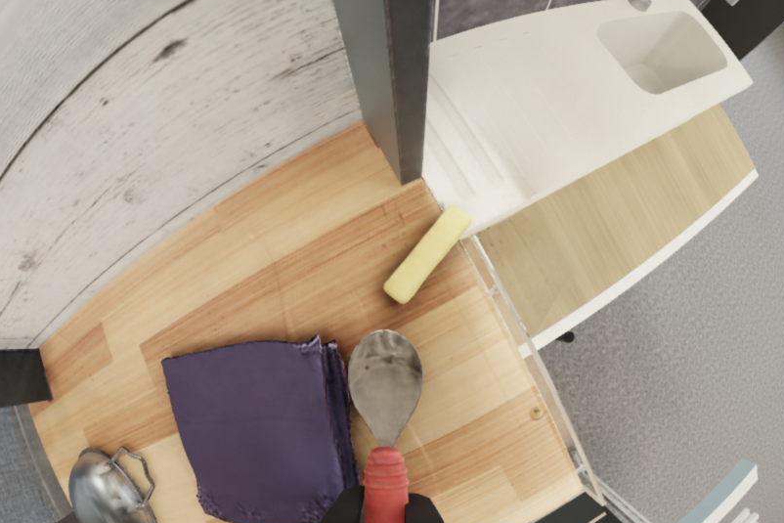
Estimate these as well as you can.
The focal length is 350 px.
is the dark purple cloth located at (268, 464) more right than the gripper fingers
nope
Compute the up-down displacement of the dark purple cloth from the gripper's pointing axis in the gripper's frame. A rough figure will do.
0.01 m up
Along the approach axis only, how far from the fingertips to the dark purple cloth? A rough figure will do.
0.02 m
